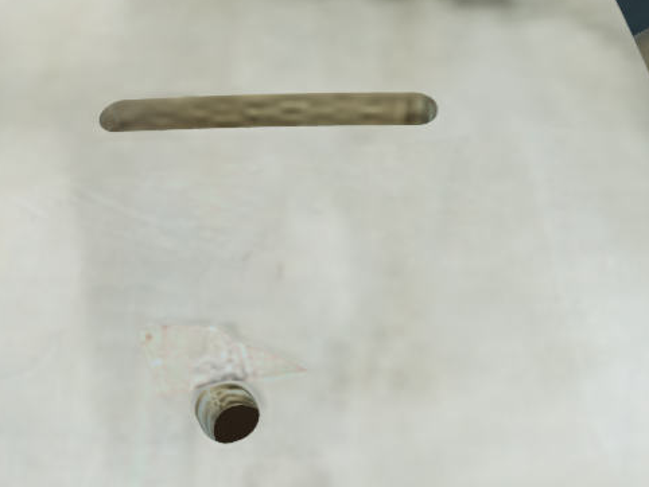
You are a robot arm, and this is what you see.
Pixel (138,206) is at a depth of 99 mm.
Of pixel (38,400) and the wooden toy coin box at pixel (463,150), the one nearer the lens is pixel (38,400).
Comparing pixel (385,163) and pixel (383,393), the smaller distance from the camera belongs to pixel (383,393).
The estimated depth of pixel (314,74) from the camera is 114 mm.
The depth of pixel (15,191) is 102 mm.
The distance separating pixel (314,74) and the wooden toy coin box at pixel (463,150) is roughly 31 mm.
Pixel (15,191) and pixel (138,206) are 24 mm apart.
